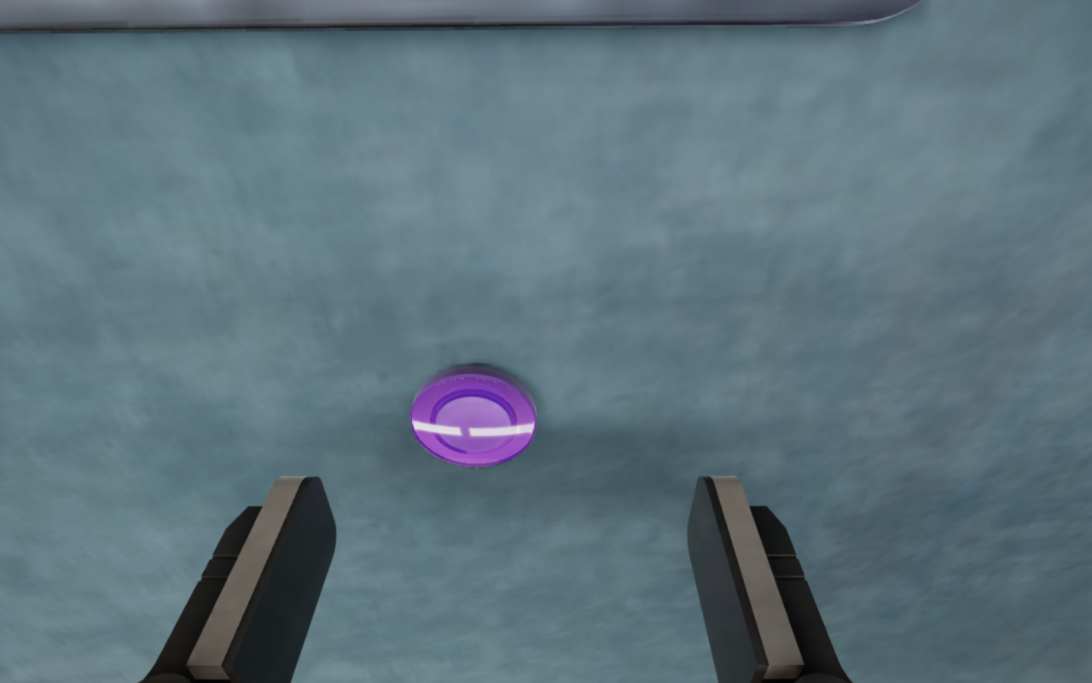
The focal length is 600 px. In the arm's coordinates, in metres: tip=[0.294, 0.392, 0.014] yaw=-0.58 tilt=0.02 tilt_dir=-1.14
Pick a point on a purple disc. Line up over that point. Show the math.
Purple disc: pixel (451, 428)
Spot straight below the gripper: (513, 416)
Gap right in the image ≈ -0.014 m
Gap up in the image ≈ -0.003 m
Image right, in the arm's axes = (cos(yaw), sin(yaw)) = (cos(-0.58), sin(-0.58)) = (0.836, -0.548)
Image up, in the arm's axes = (-sin(yaw), cos(yaw)) = (0.548, 0.836)
Move = gap right × image right + gap up × image up = -0.014 × (0.836, -0.548) + (-0.003) × (0.548, 0.836) = (-0.013, 0.005) m
New position = tip + move = (0.294, 0.392) + (-0.013, 0.005) = (0.281, 0.397) m
Distance to move = √((-0.013)² + 0.005²) = 0.014 m
Already lined up (within 0.02 m)? 0.014 < 0.02, so yes
